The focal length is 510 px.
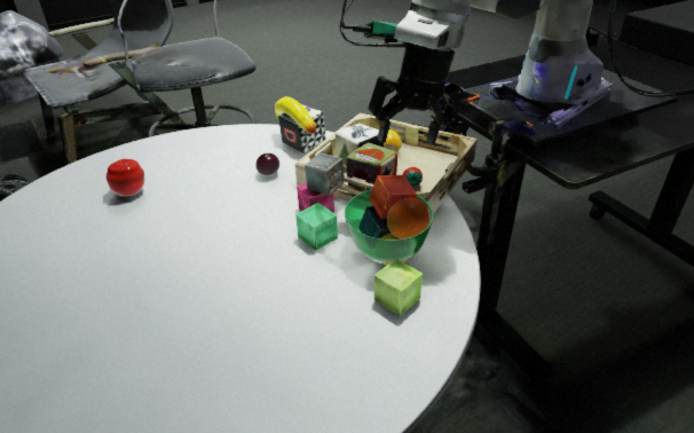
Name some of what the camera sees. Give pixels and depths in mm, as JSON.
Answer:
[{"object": "grey block", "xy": [326, 166], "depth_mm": 946}, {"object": "swivel chair", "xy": [219, 64], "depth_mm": 2116}, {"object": "light green block", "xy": [396, 281], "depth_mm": 776}, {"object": "toy banana", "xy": [294, 113], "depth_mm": 1143}]

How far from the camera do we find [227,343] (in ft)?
2.47

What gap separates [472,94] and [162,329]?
0.91 m

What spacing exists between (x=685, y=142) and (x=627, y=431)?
0.81 m

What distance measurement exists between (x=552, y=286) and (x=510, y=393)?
1.672 ft

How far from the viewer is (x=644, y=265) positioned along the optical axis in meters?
1.94

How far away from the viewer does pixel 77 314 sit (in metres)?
0.80

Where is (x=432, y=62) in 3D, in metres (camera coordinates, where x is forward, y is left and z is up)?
(0.750, -0.127, 0.230)

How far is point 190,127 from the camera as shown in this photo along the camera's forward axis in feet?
7.98

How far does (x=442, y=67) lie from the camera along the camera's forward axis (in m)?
0.76

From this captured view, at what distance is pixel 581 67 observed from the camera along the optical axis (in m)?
1.15

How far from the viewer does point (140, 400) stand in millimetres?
678

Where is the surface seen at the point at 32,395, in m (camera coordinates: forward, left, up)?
(0.687, 0.427, -0.243)

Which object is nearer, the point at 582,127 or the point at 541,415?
the point at 582,127

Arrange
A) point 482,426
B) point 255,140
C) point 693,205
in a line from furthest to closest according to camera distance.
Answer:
point 693,205 > point 482,426 > point 255,140

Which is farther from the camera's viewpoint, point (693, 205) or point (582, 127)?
point (693, 205)

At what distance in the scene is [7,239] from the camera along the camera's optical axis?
3.156 ft

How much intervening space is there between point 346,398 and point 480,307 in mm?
1005
